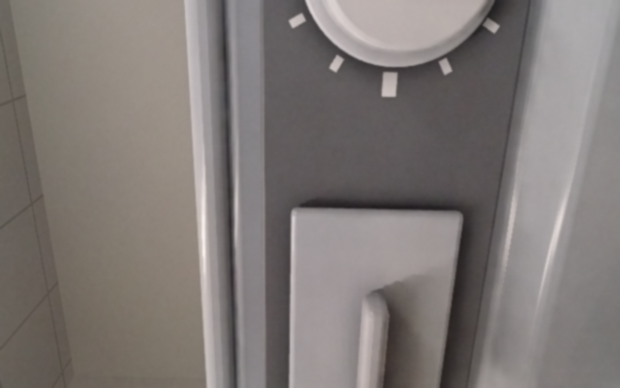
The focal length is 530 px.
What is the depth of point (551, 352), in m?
0.153
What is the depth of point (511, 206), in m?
0.155
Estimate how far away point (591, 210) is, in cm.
13.7
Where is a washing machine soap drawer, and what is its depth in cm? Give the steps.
Pixel: (348, 283)
Opposite edges: (290, 297), (452, 299)
Size in pixels = sqrt((452 - 290)^2 + (299 - 297)^2) = 162 px
True size ≈ 4.9 cm
Distance from the camera = focal length * true size / size in pixels = 530 * 4.9 / 162 = 16.0 cm
